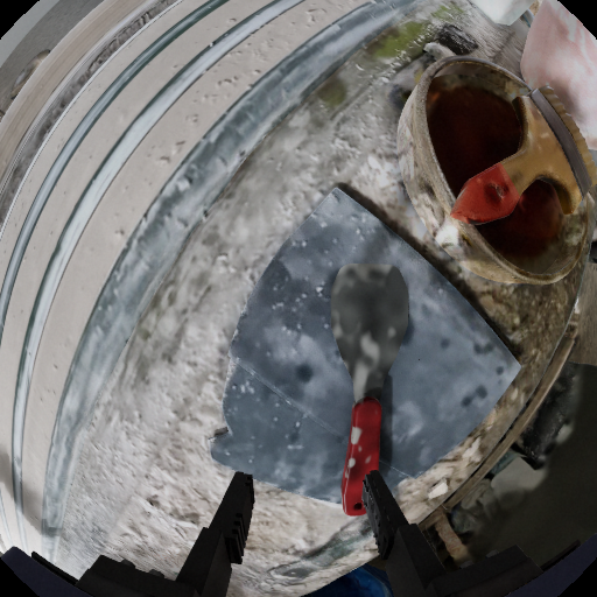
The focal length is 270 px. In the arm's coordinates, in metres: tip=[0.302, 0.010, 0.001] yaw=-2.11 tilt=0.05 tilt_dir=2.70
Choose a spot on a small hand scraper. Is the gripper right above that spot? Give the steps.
Small hand scraper: pixel (366, 343)
Spot straight below the gripper: (303, 410)
Error right in the picture ≈ 0.038 m
Error up in the picture ≈ 0.047 m
Picture right, in the arm's axes = (cos(yaw), sin(yaw)) = (cos(-2.11), sin(-2.11)) = (-0.513, -0.858)
Picture up, in the arm's axes = (-sin(yaw), cos(yaw)) = (0.858, -0.513)
Move = error right × picture right + error up × picture up = 0.038 × (-0.513, -0.858) + 0.047 × (0.858, -0.513) = (0.021, -0.057) m
Goal = tip + move = (0.302, 0.010) + (0.021, -0.057) = (0.323, -0.047) m
Length of the move = √(0.021² + (-0.057)²) = 0.061 m
Lined up (within 0.02 m)? 0.061 ≥ 0.02, so no
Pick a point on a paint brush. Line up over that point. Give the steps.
Paint brush: pixel (494, 191)
Spot straight below the gripper: (303, 410)
Error right in the picture ≈ 0.103 m
Error up in the picture ≈ 0.136 m
Picture right, in the arm's axes = (cos(yaw), sin(yaw)) = (cos(-2.11), sin(-2.11)) = (-0.513, -0.858)
Picture up, in the arm's axes = (-sin(yaw), cos(yaw)) = (0.858, -0.513)
Move = error right × picture right + error up × picture up = 0.103 × (-0.513, -0.858) + 0.136 × (0.858, -0.513) = (0.064, -0.158) m
Goal = tip + move = (0.302, 0.010) + (0.064, -0.158) = (0.366, -0.148) m
Length of the move = √(0.064² + (-0.158)²) = 0.170 m
Lined up before moving (within 0.02 m)? 0.170 ≥ 0.02, so no
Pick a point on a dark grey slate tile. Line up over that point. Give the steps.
Dark grey slate tile: pixel (285, 320)
Spot straight below the gripper: (303, 410)
Error right in the picture ≈ -0.012 m
Error up in the picture ≈ 0.061 m
Picture right, in the arm's axes = (cos(yaw), sin(yaw)) = (cos(-2.11), sin(-2.11)) = (-0.513, -0.858)
Picture up, in the arm's axes = (-sin(yaw), cos(yaw)) = (0.858, -0.513)
Move = error right × picture right + error up × picture up = -0.012 × (-0.513, -0.858) + 0.061 × (0.858, -0.513) = (0.058, -0.021) m
Goal = tip + move = (0.302, 0.010) + (0.058, -0.021) = (0.360, -0.011) m
Length of the move = √(0.058² + (-0.021)²) = 0.062 m
Lined up before moving (within 0.02 m)? 0.062 ≥ 0.02, so no
